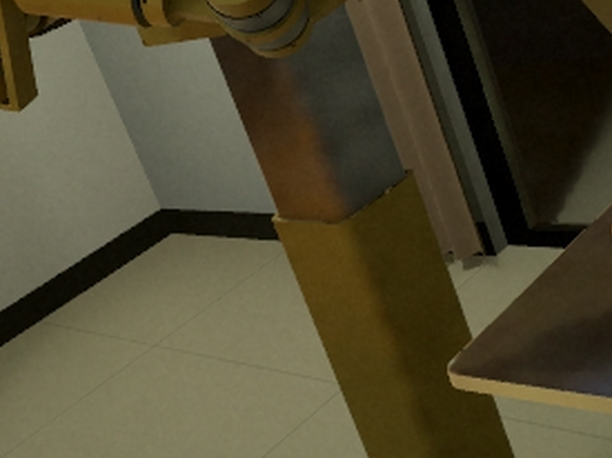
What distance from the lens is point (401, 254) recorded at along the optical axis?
1.588 metres

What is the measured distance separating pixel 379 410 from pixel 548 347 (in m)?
0.668

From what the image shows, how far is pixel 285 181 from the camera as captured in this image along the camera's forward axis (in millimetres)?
1572

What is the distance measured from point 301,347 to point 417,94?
0.703 meters

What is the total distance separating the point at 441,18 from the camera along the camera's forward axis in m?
2.806

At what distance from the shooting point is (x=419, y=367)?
1.620m

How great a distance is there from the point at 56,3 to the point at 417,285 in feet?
2.390

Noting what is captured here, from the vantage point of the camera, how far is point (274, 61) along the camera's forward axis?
1.458 meters

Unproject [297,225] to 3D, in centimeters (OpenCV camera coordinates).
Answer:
(-1.2, -0.5, 159.0)

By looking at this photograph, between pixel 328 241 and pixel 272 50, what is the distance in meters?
0.517

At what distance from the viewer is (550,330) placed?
1.065 m

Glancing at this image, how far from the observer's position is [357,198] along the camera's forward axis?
154.1 centimetres

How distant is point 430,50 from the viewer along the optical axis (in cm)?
282.7

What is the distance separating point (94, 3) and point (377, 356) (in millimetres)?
743

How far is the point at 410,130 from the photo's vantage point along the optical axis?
2.855 meters

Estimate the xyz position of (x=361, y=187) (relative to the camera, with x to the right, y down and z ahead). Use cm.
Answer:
(7.5, -5.5, 154.6)

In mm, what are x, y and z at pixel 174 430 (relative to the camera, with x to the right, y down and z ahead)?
(-316, 484, 2783)
